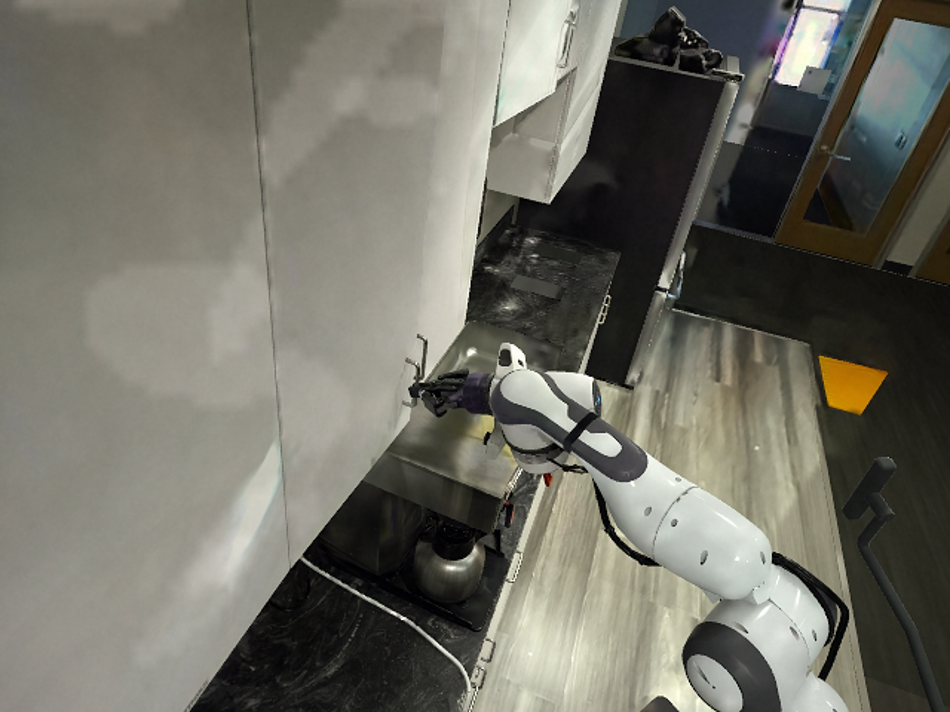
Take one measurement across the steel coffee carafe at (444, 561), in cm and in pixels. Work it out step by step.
True size ≈ 15.5 cm
Edges: (415, 554), (482, 571)
Apparent size = √((482 − 415)² + (571 − 554)²) = 69 px
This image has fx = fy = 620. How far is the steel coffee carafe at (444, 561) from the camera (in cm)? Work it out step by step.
Depth = focal length × true size / apparent size = 620 × 15.5 / 69 = 139.3 cm
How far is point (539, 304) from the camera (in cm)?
263.1
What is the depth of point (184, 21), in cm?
45.2
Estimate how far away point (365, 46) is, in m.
0.69
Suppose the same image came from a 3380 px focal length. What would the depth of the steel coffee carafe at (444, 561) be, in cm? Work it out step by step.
Depth = focal length × true size / apparent size = 3380 × 15.5 / 69 = 759.3 cm
